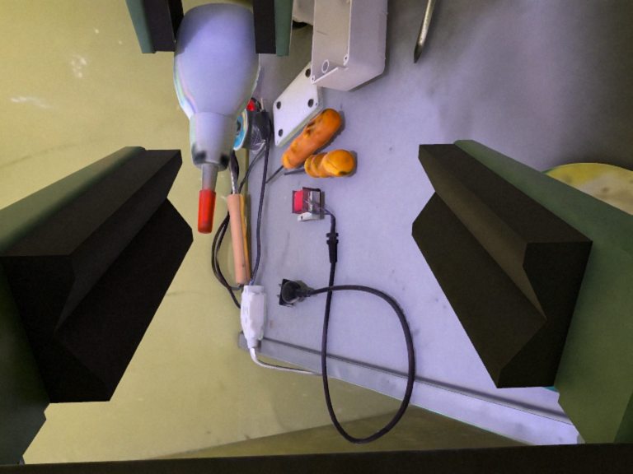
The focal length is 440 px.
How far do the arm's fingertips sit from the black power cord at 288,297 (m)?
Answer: About 0.341 m
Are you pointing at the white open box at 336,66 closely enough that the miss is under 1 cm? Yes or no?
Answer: No
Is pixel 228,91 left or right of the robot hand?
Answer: Left
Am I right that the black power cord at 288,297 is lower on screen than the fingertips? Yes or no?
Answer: Yes
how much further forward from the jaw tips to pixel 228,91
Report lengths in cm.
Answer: About 7.3 cm
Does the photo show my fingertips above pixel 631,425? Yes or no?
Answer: Yes
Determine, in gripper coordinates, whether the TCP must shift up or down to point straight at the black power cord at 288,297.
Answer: Down
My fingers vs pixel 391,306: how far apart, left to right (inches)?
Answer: Right by 2.6 in
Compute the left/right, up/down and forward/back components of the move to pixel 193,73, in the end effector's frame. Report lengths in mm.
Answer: Left by 40 mm; up by 19 mm; forward by 77 mm
